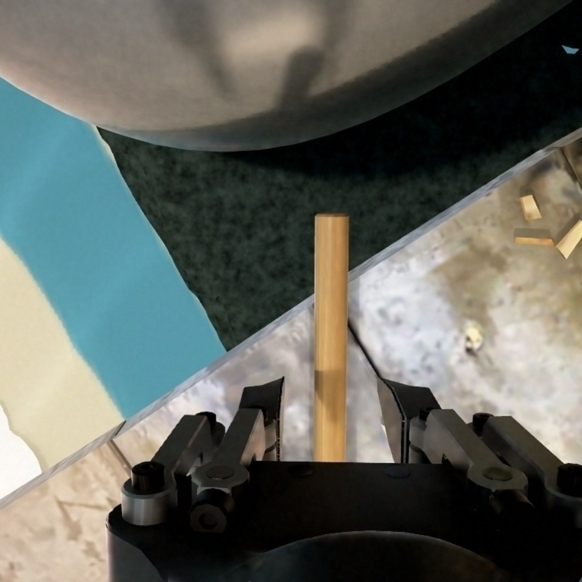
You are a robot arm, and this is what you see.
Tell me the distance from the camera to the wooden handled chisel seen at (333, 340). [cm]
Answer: Close to 24.6 cm.
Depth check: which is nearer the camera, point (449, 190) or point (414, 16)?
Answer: It's point (414, 16).
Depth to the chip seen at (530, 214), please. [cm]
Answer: About 24.6 cm from the camera.
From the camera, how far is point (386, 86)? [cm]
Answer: It's roughly 30.4 cm from the lens.
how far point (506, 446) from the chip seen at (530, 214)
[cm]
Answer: The distance is about 12.7 cm.
